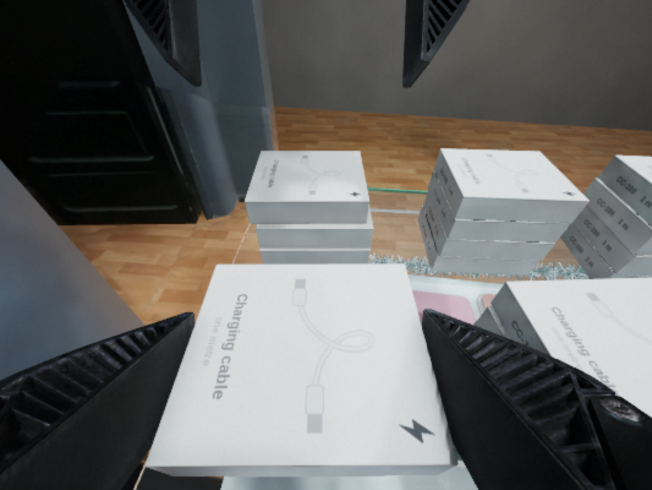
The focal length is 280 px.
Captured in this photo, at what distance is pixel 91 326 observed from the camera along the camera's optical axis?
828 millimetres

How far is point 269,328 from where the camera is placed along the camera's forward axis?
98 millimetres

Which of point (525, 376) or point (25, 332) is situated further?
point (25, 332)

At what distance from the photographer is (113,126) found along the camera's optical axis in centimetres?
133.1

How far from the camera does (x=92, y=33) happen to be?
42.65 inches

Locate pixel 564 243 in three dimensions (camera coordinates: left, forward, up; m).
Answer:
(-0.222, 0.266, 0.001)

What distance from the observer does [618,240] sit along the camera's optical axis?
213mm

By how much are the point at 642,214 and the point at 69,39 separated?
1.697 metres

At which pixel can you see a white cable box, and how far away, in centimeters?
(302, 233), 19.4 centimeters

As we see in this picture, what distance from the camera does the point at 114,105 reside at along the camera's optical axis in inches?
49.88

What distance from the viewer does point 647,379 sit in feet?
0.348

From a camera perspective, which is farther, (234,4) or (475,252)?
(234,4)

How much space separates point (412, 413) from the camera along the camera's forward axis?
0.080 meters

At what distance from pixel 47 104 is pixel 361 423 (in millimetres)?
1846

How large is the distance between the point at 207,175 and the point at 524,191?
166.1 cm

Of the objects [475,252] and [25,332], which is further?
[25,332]

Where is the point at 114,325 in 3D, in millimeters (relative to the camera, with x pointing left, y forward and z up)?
(687, 915, -261)

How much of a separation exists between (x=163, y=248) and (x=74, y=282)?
884 mm
